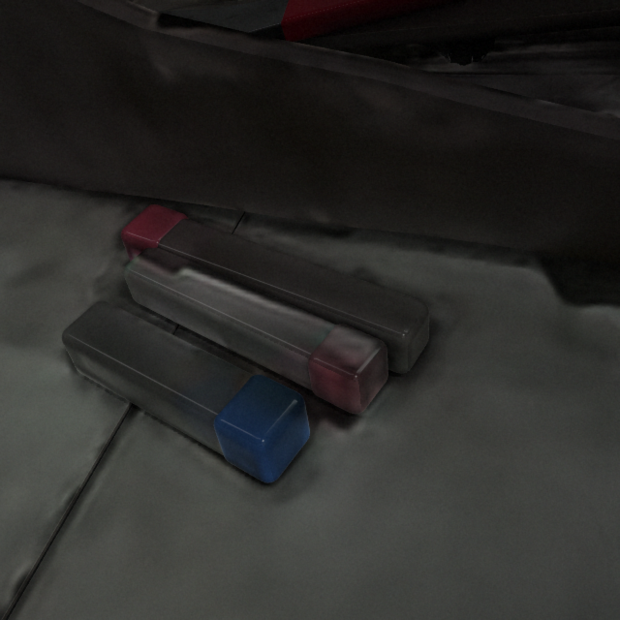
camera distance: the point at (517,37) less than the point at (301,362)? Answer: Nope
What's the range from the camera to the point at (331,207) (mm)? Just the number. Answer: 201
the clear storage tube seen at (149,355) vs the point at (42,158), which is further away Answer: point at (42,158)
I want to know how far the point at (595,201) is from the camera. (Unit: mm) Just the number. Answer: 165
From the camera's point of view, is the point at (289,45) more than 400 millimetres away? Answer: Nope
From the camera, how far is the point at (442,136) (mm)? Just the number. Answer: 158
